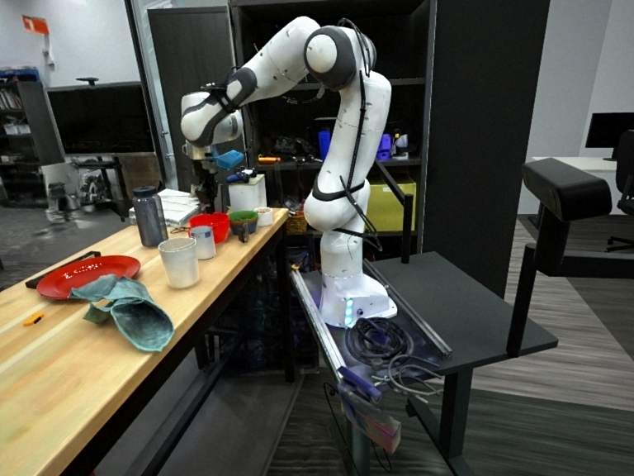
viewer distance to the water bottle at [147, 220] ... 125 centimetres
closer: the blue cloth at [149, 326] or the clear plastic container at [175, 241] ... The blue cloth
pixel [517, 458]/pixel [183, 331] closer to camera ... Pixel [183, 331]
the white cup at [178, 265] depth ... 98 centimetres
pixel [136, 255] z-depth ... 123 centimetres
